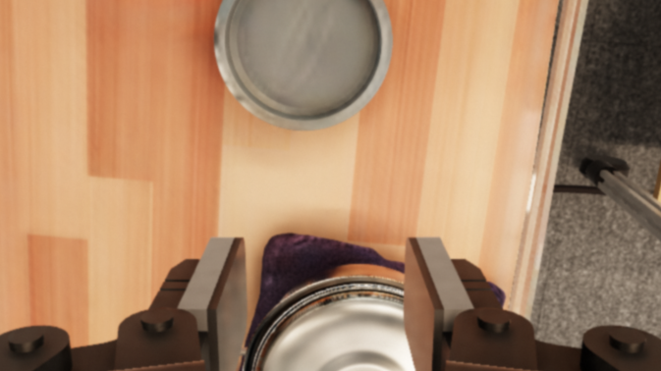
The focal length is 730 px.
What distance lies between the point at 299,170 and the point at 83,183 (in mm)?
97

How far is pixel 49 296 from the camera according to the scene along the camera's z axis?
0.339m

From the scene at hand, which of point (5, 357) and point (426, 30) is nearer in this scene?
point (5, 357)

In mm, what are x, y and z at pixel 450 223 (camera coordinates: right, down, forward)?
(53, 17, 323)

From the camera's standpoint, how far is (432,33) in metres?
0.300

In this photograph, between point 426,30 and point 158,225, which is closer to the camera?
point 426,30

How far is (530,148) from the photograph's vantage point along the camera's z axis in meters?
0.312

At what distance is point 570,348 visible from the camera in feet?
0.379

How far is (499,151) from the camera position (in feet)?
1.027

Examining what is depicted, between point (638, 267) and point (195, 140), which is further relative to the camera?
point (638, 267)

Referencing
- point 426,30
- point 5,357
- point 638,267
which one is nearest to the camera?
point 5,357

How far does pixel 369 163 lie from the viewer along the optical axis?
1.037 ft

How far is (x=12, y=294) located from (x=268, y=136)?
14.5 centimetres

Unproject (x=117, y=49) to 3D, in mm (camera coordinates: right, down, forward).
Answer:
(-90, -58, 305)

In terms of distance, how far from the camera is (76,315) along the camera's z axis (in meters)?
0.341

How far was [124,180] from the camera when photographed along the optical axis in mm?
321

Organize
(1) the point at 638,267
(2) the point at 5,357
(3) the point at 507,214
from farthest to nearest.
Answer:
(1) the point at 638,267 > (3) the point at 507,214 > (2) the point at 5,357

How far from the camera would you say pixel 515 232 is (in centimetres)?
32.3

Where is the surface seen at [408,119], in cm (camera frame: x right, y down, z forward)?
(3.3, -2.8, 31.0)

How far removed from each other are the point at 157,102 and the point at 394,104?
102 millimetres

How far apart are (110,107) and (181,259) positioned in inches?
2.97

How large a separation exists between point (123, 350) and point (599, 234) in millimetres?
846
